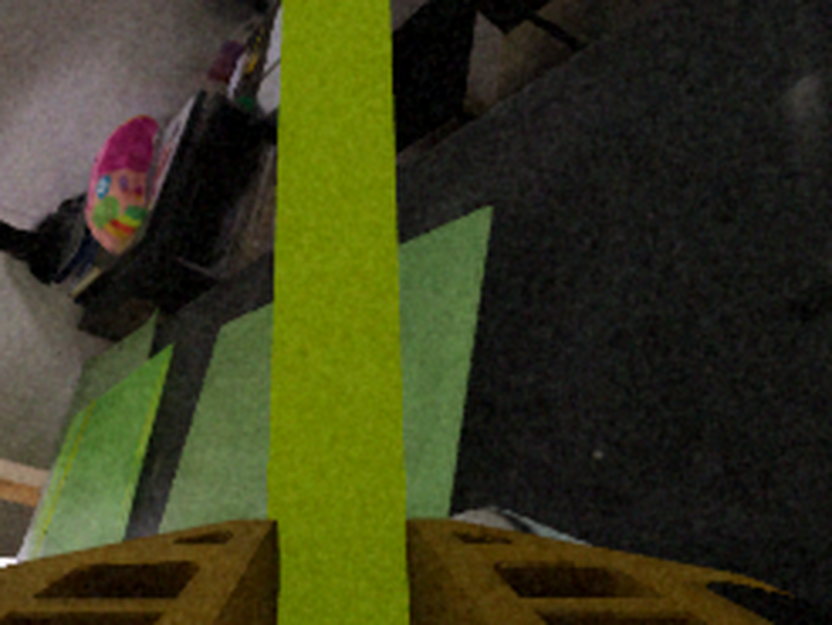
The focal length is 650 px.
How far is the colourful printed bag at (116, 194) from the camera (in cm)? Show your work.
True span ≈ 18.3 cm
Endpoints: (108, 252), (129, 118)
Span in pixels = √((129 - 108)² + (252 - 118)²) = 136 px
Depth = focal length × true span / span in pixels = 650 × 18.3 / 136 = 87.5 cm
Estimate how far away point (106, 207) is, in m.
0.814
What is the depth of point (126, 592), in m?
0.060
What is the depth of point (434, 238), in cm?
38.3
